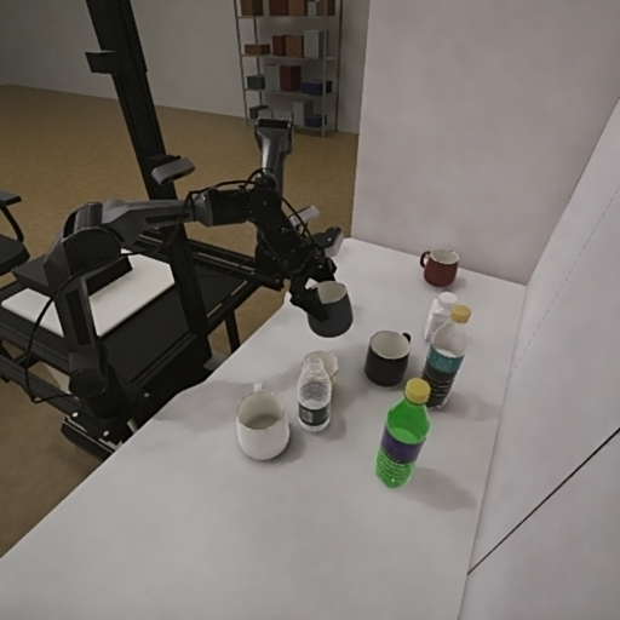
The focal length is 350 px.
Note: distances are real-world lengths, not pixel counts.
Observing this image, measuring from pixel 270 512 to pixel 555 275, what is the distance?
2.268 ft

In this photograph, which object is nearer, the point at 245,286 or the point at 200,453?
the point at 200,453

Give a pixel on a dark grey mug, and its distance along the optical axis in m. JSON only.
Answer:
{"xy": [339, 306], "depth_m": 0.647}

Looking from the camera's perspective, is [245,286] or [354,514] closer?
[354,514]

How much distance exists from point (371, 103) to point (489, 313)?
0.669 metres

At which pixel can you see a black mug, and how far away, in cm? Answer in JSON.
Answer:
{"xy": [380, 363], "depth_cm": 71.5}

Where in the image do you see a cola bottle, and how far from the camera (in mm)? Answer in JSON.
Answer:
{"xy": [438, 365], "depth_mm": 627}

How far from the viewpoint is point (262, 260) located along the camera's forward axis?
111.4 centimetres

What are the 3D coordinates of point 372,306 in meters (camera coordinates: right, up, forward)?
(0.172, 0.008, 0.964)

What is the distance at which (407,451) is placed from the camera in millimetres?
501

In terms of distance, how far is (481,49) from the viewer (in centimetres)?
80.0

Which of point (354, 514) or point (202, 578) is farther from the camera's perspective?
point (354, 514)

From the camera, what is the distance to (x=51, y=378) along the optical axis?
1722 mm

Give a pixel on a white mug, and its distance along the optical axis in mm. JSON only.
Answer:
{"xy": [264, 438], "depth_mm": 590}

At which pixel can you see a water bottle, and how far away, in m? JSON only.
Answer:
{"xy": [314, 383], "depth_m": 0.588}

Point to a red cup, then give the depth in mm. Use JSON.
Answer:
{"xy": [441, 273], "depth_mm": 988}

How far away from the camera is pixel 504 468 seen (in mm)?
526

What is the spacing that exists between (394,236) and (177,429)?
878 mm

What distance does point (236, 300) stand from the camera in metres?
1.096

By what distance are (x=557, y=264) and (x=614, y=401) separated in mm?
532

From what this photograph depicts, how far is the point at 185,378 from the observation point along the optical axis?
1327 mm

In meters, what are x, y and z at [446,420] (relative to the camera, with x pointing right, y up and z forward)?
(0.270, -0.219, 0.692)

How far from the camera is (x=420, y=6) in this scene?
81.3cm
